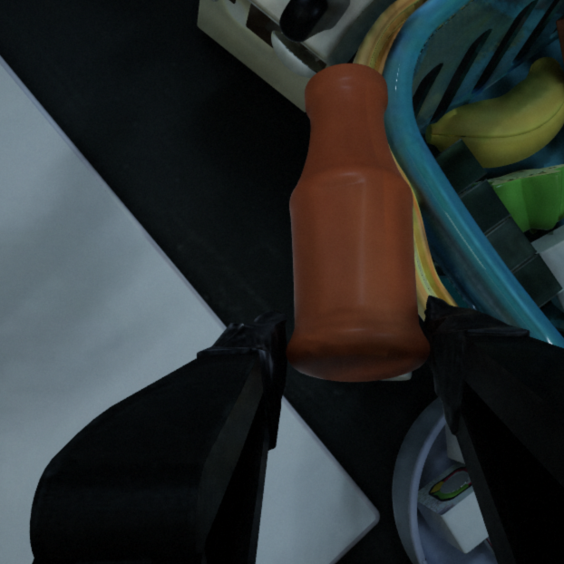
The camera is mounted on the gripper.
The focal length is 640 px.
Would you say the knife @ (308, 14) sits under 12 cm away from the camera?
no
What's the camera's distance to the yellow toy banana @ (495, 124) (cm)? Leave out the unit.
32.4
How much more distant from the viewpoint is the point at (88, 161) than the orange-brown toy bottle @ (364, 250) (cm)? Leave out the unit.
18.6
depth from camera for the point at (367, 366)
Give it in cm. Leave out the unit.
13.7
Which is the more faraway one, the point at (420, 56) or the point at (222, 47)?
point at (222, 47)
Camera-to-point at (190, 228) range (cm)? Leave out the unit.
33.0
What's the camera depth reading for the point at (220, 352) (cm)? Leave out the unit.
11.8
